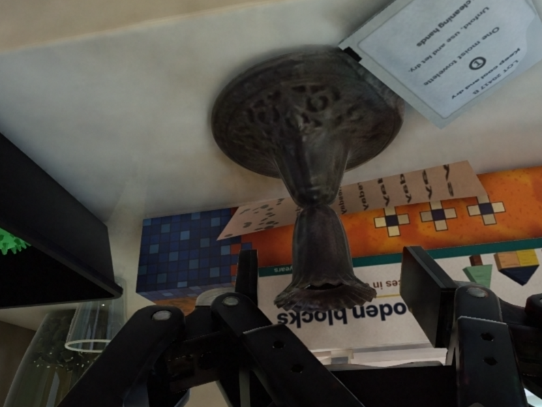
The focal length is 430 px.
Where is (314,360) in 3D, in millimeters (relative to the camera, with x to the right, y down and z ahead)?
(9, 33, 88)

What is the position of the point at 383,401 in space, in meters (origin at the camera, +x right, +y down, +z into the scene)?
(0.023, 0.041, 0.086)

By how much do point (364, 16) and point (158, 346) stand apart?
0.14 m

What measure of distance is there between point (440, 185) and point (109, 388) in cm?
21.1

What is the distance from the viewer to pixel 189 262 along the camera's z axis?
27.6 centimetres

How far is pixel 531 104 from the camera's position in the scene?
0.21 metres

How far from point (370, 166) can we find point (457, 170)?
0.05m

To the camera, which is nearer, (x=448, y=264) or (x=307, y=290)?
(x=307, y=290)

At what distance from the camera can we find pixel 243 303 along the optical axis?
0.394ft

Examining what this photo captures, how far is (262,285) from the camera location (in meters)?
0.25

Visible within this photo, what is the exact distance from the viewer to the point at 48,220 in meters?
0.23

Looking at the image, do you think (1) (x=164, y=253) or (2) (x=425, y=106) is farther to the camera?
(1) (x=164, y=253)

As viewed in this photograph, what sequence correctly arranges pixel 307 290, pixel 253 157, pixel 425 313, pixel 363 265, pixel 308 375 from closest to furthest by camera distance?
pixel 308 375 → pixel 425 313 → pixel 307 290 → pixel 253 157 → pixel 363 265

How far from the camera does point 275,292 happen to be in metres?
0.25

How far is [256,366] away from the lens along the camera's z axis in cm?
9.1

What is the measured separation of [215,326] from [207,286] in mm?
154

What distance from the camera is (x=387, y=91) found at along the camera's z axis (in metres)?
0.19
